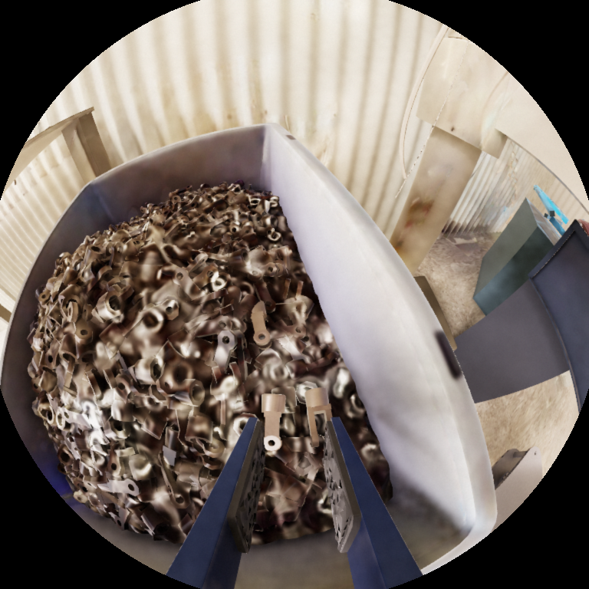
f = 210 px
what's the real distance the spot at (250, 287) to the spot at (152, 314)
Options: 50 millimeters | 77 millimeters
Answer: 77 millimeters
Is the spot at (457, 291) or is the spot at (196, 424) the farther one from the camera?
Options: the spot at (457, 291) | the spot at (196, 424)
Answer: the spot at (457, 291)
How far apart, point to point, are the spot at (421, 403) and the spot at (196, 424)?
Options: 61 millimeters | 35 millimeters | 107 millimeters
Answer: 107 millimeters
